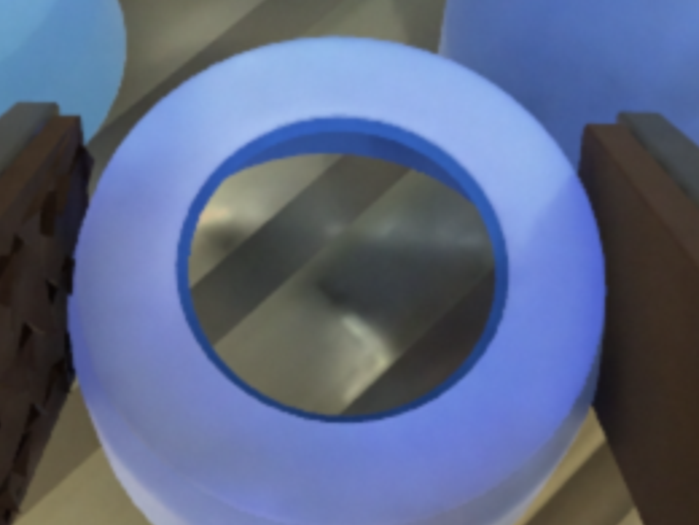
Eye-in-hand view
Prompt: Which object has the greater depth, the blue ring collar at <254, 467> or the spot at pixel <71, 22>? Answer in JSON.
Response: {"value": "spot at pixel <71, 22>"}

Prompt: how far away is the spot at pixel <154, 397> from the camera in this shot
I need it in mm. Answer in JSON.
Response: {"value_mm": 80}

Prompt: What's the z-distance of the spot at pixel <600, 103> from the camera? I need it in mm. Answer in JSON.
Response: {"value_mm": 112}

Prompt: Depth difference? the spot at pixel <332, 332> vs. the spot at pixel <409, 415>. I need it in mm. Answer in JSON.
Response: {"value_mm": 50}

Prompt: the spot at pixel <625, 359> or the spot at pixel <310, 17> nearer to camera
Answer in JSON.
Response: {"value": "spot at pixel <625, 359>"}

Prompt: Not the pixel distance, the real one: how far is the blue ring collar at <254, 467> from the spot at pixel <154, 397>? I need it in mm. Answer in JSON.
Response: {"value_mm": 9}

